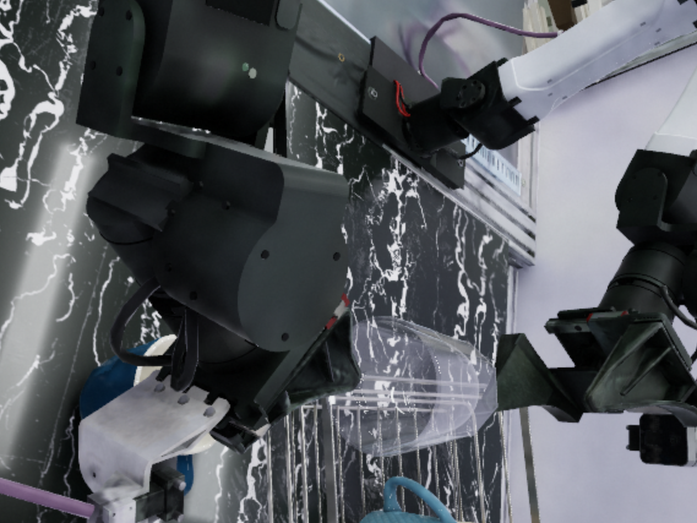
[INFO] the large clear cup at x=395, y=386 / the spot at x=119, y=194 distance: 26.0cm
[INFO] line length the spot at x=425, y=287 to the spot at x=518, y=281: 28.5cm
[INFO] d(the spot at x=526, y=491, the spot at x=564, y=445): 8.0cm
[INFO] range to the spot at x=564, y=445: 100.6cm
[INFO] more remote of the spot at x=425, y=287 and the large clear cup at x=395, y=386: The spot at x=425, y=287
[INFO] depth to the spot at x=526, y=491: 101.4cm
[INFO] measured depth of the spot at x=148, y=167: 32.2cm
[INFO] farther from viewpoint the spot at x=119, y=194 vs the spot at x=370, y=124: The spot at x=370, y=124
